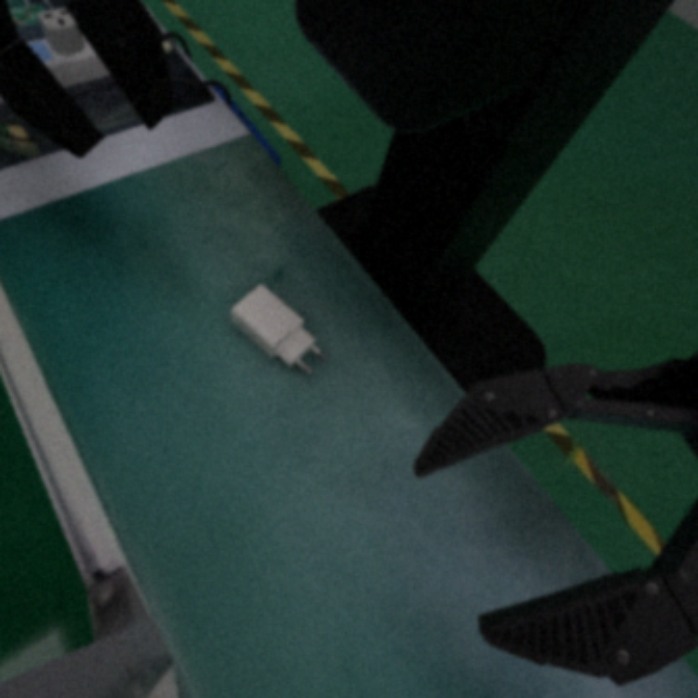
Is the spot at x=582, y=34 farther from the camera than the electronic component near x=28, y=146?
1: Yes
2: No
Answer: 2
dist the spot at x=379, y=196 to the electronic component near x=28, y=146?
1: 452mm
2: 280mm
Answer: 1
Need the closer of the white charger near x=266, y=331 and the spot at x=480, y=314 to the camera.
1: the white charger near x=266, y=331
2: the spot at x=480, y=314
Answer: 1
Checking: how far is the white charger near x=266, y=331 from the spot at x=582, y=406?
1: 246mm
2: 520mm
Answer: 1
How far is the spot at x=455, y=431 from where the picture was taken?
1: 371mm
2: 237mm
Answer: 2
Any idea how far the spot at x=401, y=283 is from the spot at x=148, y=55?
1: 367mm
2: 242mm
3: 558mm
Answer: 3
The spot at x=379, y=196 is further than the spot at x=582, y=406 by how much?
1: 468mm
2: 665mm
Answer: 1
